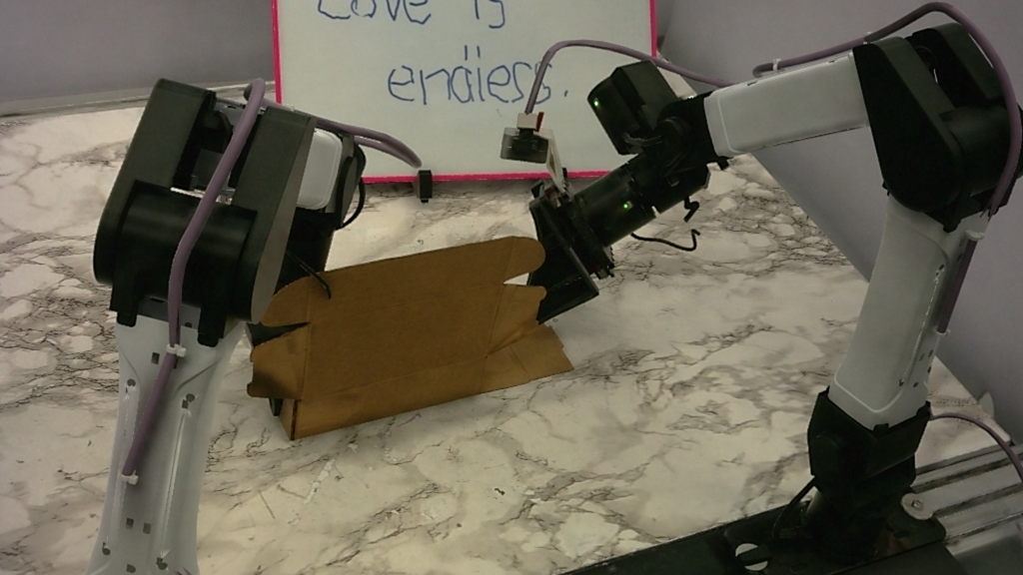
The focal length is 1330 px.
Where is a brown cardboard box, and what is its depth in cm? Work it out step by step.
Position in the image: (384, 331)
Opposite edges: (252, 369), (544, 298)
Size in pixels = √((544 - 252)² + (369 - 298)²) = 301 px
Actual size ≈ 26.2 cm
Depth = focal length × actual size / size in pixels = 1330 × 26.2 / 301 = 115.8 cm
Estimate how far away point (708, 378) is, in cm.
128.9
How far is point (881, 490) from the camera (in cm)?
108.3
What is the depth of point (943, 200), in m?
0.895
